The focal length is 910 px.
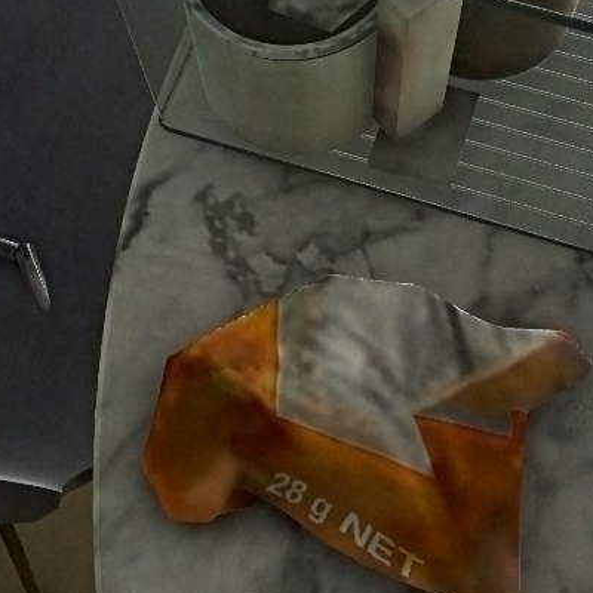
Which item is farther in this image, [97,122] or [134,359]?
[97,122]

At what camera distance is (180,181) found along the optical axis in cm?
36.9

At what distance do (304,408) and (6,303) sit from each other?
43.3 cm

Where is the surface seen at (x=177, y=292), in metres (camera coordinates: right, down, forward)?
(-0.045, -0.001, 0.351)

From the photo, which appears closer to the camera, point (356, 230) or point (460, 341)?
point (460, 341)

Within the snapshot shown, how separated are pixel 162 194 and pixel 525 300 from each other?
14.8 cm

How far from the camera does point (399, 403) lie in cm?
28.3

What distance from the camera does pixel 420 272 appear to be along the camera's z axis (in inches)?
13.79

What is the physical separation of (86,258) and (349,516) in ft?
1.426

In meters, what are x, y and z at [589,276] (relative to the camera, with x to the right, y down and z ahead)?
(0.113, -0.008, 0.347)

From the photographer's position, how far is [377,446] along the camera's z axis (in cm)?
28.7

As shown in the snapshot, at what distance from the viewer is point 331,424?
28.9cm

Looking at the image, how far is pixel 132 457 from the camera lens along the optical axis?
32.9cm

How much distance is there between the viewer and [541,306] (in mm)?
343

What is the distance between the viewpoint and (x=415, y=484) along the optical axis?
283 mm

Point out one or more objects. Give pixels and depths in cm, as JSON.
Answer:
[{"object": "chair", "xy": [18, 550], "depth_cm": 91.2}]

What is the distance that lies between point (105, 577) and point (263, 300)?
0.114 metres
